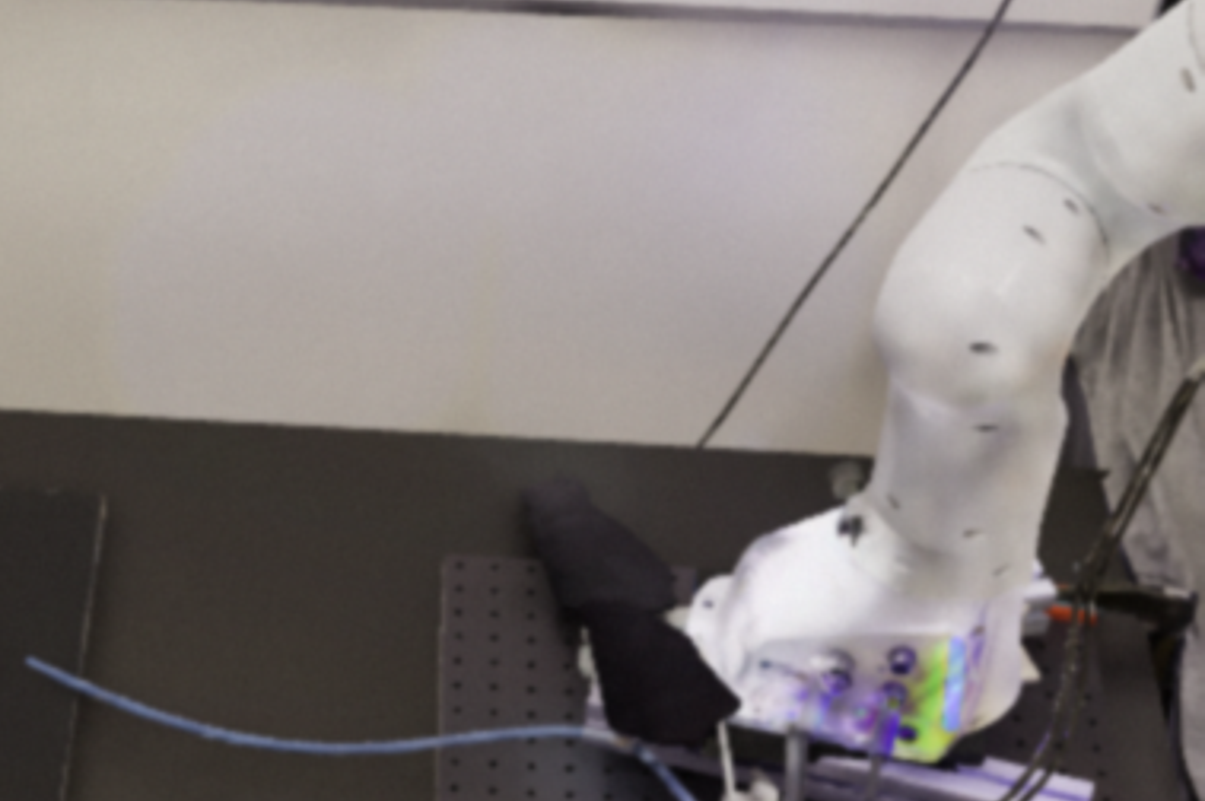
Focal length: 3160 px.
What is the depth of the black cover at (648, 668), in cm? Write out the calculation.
True span ≈ 7.0 cm
Opposite edges: (604, 705), (687, 636)
Apparent span = √((687 − 604)² + (705 − 636)²) = 108 px
Depth = focal length × true span / apparent span = 3160 × 7.0 / 108 = 204.8 cm
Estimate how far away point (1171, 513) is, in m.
2.321
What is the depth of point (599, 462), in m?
2.371
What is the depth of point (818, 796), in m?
2.093
